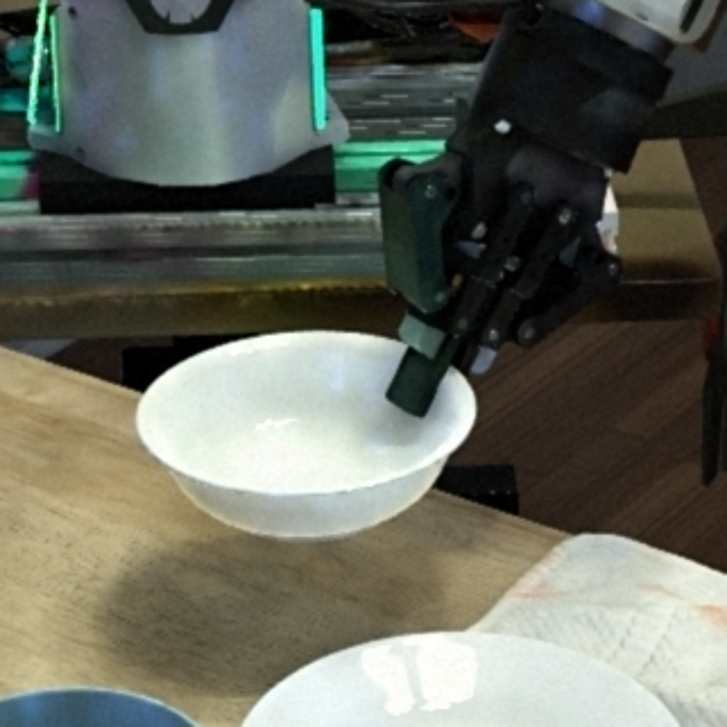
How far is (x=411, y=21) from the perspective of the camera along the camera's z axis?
1.777 metres

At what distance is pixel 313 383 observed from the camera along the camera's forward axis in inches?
44.83

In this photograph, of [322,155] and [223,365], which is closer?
[223,365]

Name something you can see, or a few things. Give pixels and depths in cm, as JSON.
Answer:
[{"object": "white bowl", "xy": [318, 472], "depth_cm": 110.2}]

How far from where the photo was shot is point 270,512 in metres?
1.037

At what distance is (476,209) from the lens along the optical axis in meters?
1.082

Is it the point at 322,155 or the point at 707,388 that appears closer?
the point at 322,155

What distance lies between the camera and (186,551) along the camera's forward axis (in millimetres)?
1169

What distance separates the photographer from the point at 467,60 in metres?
1.766

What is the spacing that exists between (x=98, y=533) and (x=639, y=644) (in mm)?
255

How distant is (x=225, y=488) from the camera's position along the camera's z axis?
102.7 cm

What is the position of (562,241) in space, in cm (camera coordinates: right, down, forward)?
(8.3, -5.1, 111.6)

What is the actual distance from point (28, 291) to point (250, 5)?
20.5 centimetres

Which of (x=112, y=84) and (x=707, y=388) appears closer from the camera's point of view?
(x=112, y=84)

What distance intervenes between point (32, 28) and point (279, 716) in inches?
33.13

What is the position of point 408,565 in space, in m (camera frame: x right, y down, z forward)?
(0.020, 0.088, 1.157)

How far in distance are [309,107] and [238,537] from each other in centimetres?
43.4

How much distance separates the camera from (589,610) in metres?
1.102
